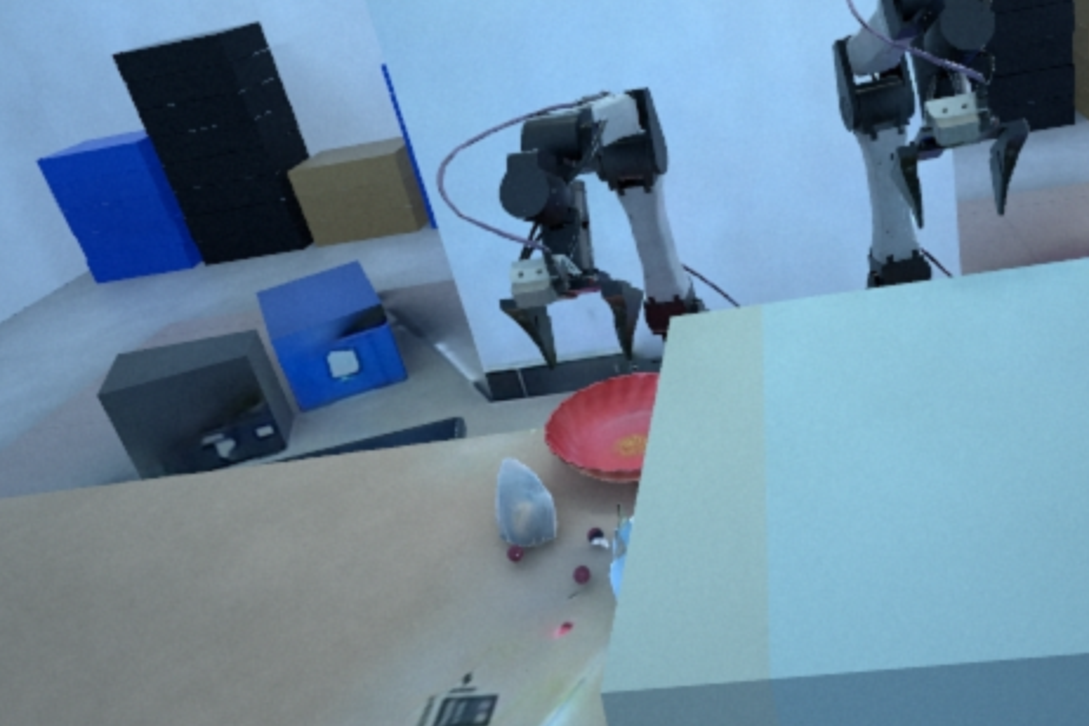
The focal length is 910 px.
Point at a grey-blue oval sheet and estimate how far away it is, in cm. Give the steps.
Position in the image: (524, 496)
Endpoints: (525, 466), (525, 546)
Size in pixels = 546 - 466 = 80 px
Real size ≈ 10.2 cm
Distance from the camera = focal length * real size / size in pixels = 910 * 10.2 / 80 = 116.0 cm
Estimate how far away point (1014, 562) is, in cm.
56.7
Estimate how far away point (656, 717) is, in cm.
54.1
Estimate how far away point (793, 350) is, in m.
0.872
